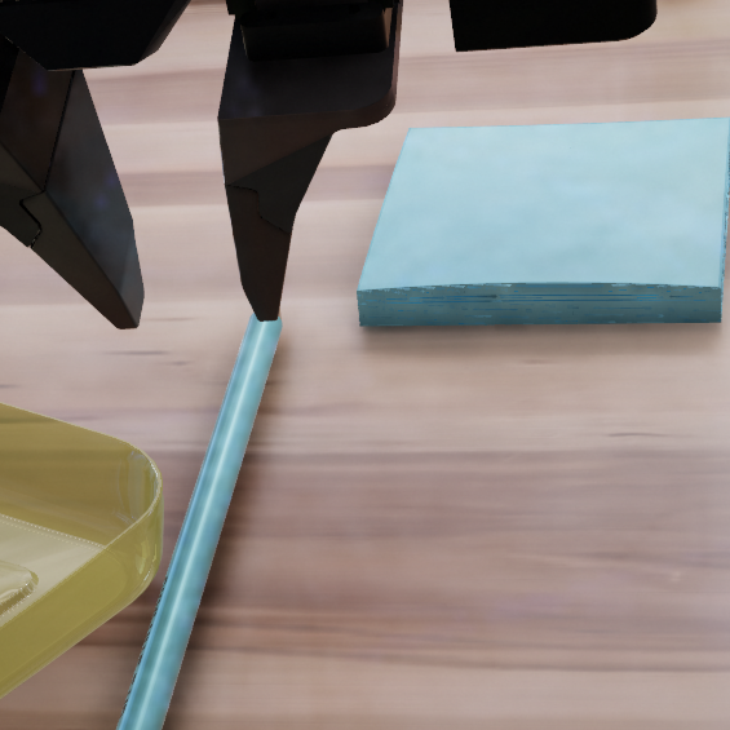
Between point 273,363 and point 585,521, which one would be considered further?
point 273,363

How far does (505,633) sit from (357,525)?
44mm

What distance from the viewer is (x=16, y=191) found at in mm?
397

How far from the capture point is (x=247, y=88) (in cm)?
38.0

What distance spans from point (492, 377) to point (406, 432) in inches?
0.96

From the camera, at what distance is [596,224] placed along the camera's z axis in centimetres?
49.2

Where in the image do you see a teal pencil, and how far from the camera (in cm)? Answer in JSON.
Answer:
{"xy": [162, 664], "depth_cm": 38.8}

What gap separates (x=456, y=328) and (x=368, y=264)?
0.02 metres

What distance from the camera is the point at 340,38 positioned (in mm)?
380

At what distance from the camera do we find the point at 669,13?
23.86 inches

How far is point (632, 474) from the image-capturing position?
43.4 centimetres

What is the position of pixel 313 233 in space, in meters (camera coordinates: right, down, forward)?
(-0.012, -0.030, 0.527)

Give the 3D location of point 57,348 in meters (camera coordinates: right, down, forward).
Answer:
(-0.066, -0.004, 0.497)

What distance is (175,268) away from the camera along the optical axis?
521 mm

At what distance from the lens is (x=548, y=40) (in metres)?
0.36

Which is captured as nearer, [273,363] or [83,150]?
[83,150]

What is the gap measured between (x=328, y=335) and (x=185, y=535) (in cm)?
8.3

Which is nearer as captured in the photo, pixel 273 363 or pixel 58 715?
pixel 58 715
